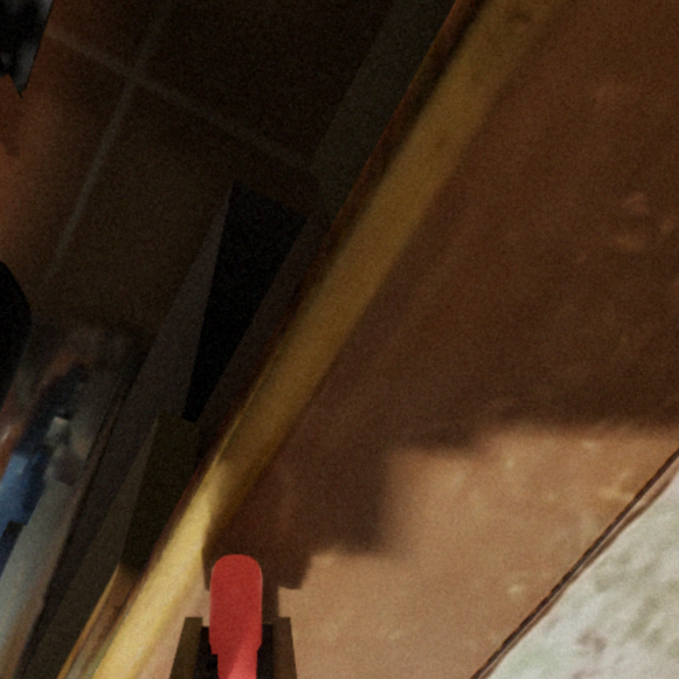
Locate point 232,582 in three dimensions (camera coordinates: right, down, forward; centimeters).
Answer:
(-2.0, 4.4, 12.0)

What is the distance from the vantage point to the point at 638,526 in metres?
0.152

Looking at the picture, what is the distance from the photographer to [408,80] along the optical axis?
0.143 m

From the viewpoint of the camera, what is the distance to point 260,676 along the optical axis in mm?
121

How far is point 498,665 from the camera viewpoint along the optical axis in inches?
6.62

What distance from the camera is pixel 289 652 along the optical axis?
128mm

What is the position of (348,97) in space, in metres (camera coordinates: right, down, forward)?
(0.002, -0.077, 0.204)

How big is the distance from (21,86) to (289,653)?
734 mm

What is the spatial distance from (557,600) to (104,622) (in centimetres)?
11.6

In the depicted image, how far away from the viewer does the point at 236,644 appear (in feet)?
0.409

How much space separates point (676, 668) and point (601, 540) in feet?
0.155

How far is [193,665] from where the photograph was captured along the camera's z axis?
0.401 feet

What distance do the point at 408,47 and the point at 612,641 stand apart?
14.9 centimetres

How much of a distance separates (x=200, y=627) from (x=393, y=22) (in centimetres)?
16.5

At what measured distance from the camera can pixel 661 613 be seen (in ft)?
0.539

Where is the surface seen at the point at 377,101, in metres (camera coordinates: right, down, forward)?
(0.009, -0.060, 0.163)

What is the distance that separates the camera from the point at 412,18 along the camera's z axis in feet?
0.544
